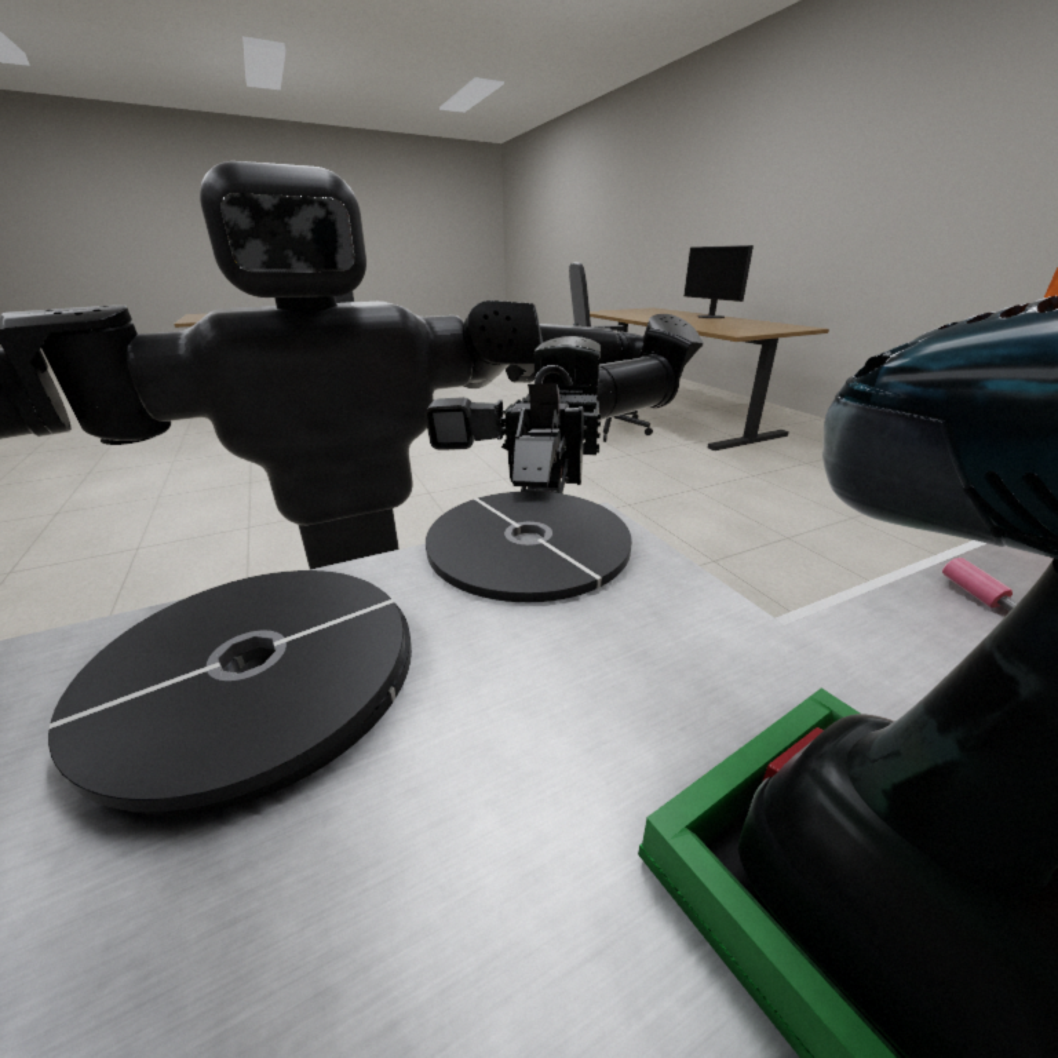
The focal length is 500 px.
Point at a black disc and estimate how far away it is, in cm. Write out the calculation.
Pixel: (597, 537)
Endpoints: (426, 546), (630, 546)
Span in the image = 630 - 426 = 204 px
True span ~ 13.4 cm
Distance = focal length * true span / span in the image = 500 * 13.4 / 204 = 32.8 cm
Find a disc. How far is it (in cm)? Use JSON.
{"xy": [324, 762], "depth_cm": 19.2}
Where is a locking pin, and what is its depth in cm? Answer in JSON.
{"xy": [999, 594], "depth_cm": 27.0}
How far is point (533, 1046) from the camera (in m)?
0.12
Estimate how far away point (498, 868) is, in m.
0.16
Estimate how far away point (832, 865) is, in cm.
12.0
